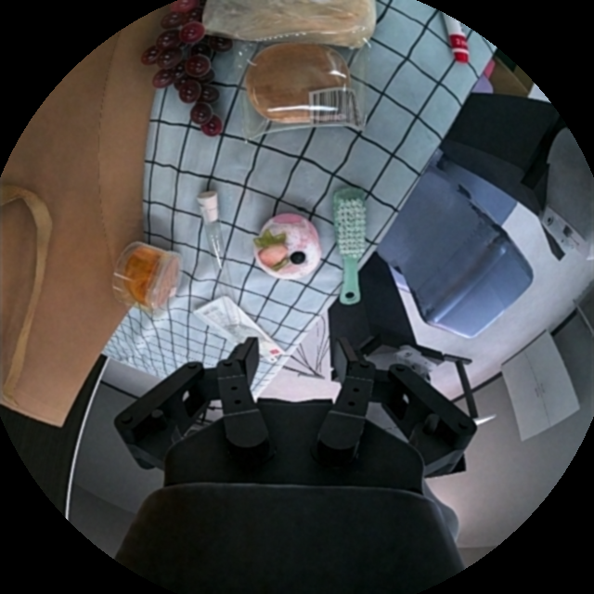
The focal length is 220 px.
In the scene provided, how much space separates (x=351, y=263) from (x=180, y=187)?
0.696 ft

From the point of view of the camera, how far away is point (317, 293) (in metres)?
0.30

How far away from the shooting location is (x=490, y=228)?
0.21 m

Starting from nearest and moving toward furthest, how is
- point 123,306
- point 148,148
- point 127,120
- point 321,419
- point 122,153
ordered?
point 321,419 → point 127,120 → point 122,153 → point 148,148 → point 123,306

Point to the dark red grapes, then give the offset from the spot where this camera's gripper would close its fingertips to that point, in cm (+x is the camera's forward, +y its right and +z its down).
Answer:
(187,83), offset (-5.1, -8.5, -20.5)

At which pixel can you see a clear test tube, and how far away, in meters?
[213, 222], 0.207 meters

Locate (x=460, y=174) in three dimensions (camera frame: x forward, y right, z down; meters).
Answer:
(0.419, 0.446, -0.333)

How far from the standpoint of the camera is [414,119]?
13.4cm

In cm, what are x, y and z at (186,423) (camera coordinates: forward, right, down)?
(8.3, -5.2, 6.0)

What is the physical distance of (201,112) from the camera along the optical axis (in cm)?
11.6

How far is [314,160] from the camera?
17.8cm

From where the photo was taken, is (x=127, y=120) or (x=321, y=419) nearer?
(x=321, y=419)

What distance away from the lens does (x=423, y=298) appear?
32.7cm

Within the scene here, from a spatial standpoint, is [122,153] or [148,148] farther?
[148,148]

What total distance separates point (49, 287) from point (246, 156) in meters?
0.22

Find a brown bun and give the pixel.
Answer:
(311, 76)

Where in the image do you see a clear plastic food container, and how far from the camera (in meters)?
[137,254], 0.203 meters

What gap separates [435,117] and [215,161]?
0.714ft

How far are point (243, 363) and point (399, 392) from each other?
0.08 meters

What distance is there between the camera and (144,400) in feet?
0.23

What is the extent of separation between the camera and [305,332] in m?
0.37

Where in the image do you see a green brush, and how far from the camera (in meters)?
(346, 210), 0.194 meters
